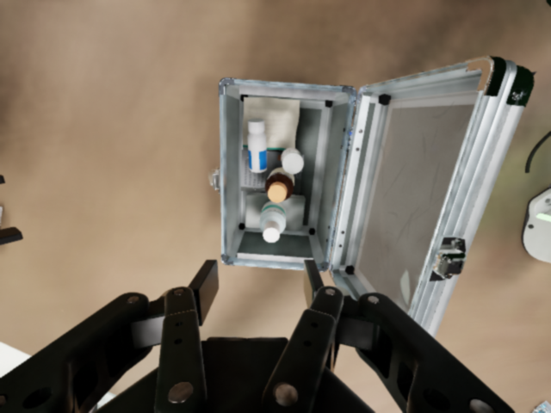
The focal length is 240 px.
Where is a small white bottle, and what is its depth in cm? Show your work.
Pixel: (293, 164)
Edge pixels: (292, 147), (292, 173)
Apparent size = 173 - 147 = 26 px
Actual size ≈ 4.2 cm
Depth = focal length × actual size / apparent size = 240 × 4.2 / 26 = 38.8 cm
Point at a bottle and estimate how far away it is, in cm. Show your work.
Pixel: (256, 144)
Edge pixels: (255, 118), (258, 172)
Apparent size = √((258 - 255)² + (172 - 118)²) = 54 px
Actual size ≈ 8.3 cm
Depth = focal length × actual size / apparent size = 240 × 8.3 / 54 = 36.9 cm
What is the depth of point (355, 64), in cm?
37.4
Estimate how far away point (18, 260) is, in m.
0.521
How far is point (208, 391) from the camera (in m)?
0.067
